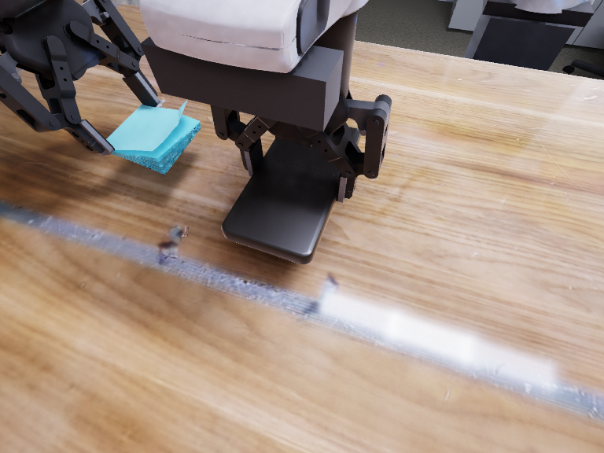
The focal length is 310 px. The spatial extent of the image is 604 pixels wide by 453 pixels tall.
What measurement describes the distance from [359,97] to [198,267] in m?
0.322

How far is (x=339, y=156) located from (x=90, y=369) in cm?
26.5

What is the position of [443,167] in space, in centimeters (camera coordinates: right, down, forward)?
(16.7, -7.0, 36.5)

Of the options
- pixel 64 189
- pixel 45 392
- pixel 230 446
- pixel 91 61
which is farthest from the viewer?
pixel 64 189

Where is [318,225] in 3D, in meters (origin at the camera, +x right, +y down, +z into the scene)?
(0.014, -0.001, 0.263)

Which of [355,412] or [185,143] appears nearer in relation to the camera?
[355,412]

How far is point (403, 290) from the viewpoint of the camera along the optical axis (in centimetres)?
28.3

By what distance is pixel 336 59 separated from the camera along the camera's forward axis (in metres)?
0.133

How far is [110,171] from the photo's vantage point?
373mm

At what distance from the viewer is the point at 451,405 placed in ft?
0.764

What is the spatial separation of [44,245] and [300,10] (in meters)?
0.350

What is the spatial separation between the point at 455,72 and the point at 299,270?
1.327 ft

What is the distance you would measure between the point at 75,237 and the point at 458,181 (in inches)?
16.60

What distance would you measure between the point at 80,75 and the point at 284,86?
0.851 feet

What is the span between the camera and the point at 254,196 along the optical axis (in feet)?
0.921

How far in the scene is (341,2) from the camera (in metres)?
0.140

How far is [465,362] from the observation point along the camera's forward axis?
24.9 centimetres

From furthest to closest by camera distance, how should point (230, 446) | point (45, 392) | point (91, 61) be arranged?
point (91, 61), point (45, 392), point (230, 446)

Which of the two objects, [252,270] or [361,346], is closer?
[361,346]

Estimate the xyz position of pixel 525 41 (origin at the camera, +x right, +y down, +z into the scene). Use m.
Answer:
(0.419, -0.347, 0.578)

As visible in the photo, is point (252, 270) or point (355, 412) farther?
point (252, 270)

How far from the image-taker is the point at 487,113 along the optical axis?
41.7 centimetres

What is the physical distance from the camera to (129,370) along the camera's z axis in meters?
0.251
